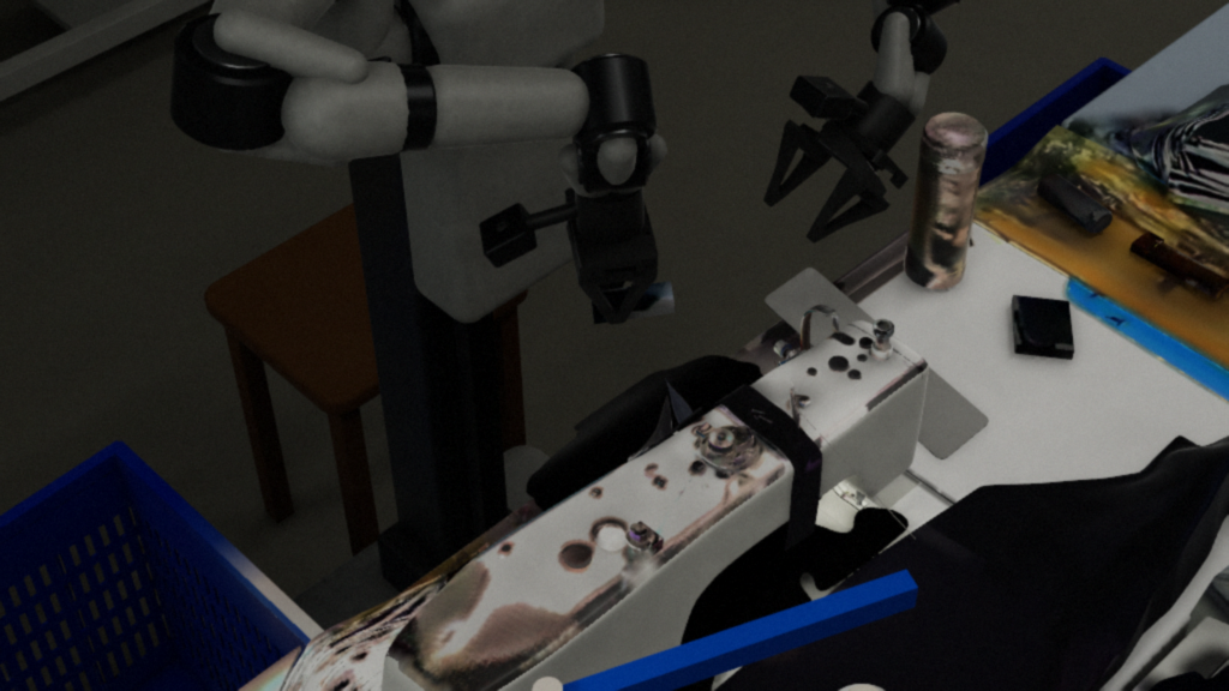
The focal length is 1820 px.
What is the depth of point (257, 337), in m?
2.332
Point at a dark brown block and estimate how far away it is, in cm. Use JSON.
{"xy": [1182, 263], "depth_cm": 197.9}
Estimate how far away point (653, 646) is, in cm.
149.9
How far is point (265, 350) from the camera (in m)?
2.318
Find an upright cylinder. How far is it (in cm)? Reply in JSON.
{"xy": [936, 229], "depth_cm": 189.2}
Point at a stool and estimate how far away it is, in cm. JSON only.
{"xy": [328, 329], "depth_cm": 234.1}
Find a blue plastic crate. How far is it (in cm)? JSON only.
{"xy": [150, 503], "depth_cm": 221.6}
